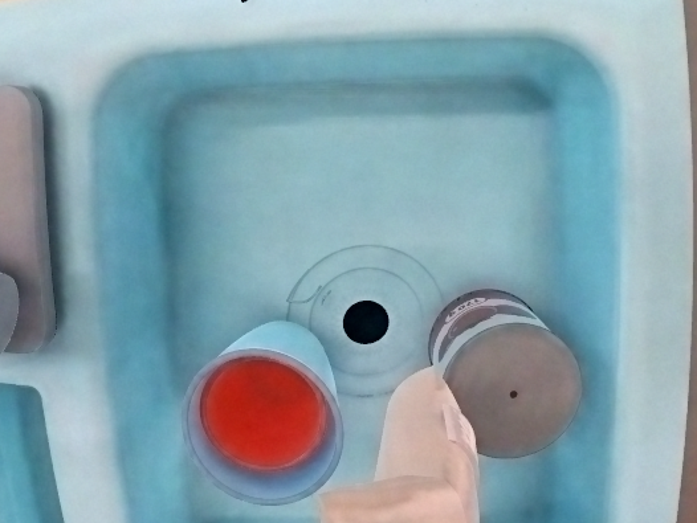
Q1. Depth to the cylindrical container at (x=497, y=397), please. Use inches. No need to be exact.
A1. I'd estimate 8 inches.

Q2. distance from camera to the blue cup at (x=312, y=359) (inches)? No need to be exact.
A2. 9 inches, roughly.

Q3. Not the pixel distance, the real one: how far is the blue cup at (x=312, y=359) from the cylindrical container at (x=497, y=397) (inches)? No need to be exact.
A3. Just about 2 inches.

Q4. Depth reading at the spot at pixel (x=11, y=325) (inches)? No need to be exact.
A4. 8 inches from the camera.

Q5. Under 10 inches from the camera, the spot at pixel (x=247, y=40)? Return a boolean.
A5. True

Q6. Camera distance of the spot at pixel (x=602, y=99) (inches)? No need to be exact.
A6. Roughly 8 inches from the viewpoint.

